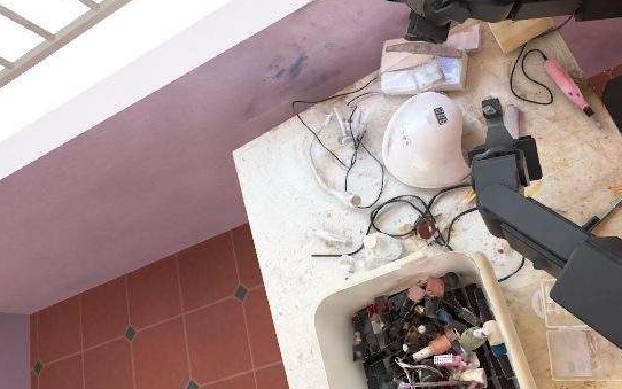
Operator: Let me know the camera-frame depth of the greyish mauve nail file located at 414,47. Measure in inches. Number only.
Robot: 46.5
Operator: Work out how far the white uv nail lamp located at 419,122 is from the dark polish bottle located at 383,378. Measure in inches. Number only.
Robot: 18.9
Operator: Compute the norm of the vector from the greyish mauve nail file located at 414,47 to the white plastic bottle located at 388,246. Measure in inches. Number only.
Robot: 16.9
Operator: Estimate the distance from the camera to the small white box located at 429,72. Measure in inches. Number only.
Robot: 44.8
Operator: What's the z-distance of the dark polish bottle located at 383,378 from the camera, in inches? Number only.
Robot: 41.5
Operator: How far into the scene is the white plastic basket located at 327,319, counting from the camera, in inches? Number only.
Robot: 41.9
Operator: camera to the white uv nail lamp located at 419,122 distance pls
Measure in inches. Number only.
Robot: 41.8
